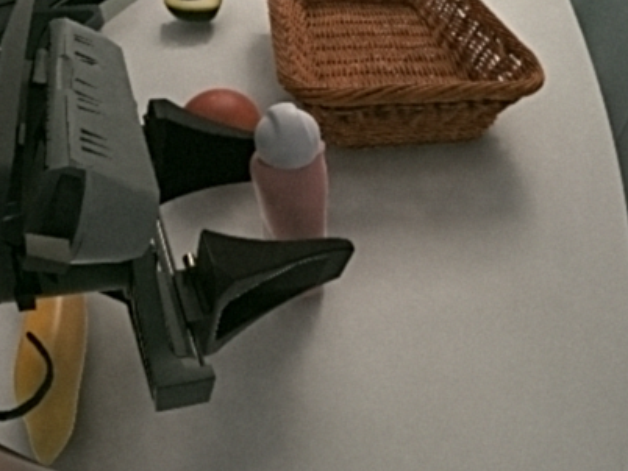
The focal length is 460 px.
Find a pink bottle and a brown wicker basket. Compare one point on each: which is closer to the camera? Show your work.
Pink bottle: at (285, 142), depth ~ 17.7 cm
Brown wicker basket: at (471, 92), depth ~ 25.9 cm
Comparison: 17.7 < 25.9
Closer to the camera: pink bottle
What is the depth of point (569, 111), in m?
0.35
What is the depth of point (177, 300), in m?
0.16
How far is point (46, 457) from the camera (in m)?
0.19
